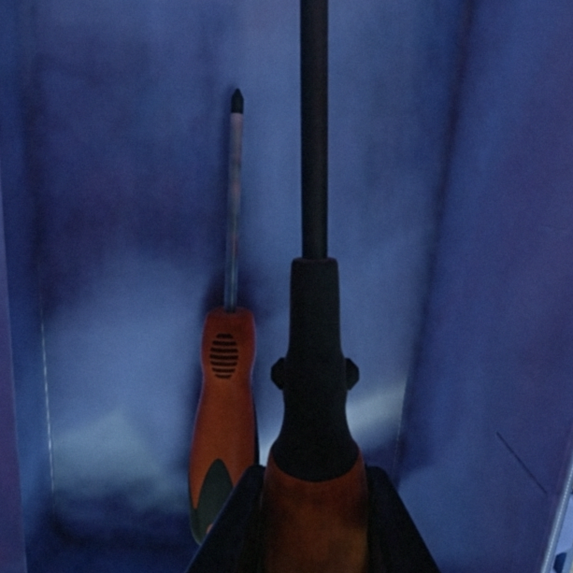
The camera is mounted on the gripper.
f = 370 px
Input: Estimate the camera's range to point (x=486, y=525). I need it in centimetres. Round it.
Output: approx. 9 centimetres
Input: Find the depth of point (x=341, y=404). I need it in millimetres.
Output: approx. 79 millimetres
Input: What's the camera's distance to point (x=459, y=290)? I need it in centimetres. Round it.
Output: approx. 11 centimetres
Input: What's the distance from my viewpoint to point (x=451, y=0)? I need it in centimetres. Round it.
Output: approx. 10 centimetres
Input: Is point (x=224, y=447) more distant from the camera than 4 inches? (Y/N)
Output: Y
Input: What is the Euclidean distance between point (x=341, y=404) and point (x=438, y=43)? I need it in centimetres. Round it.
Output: approx. 11 centimetres
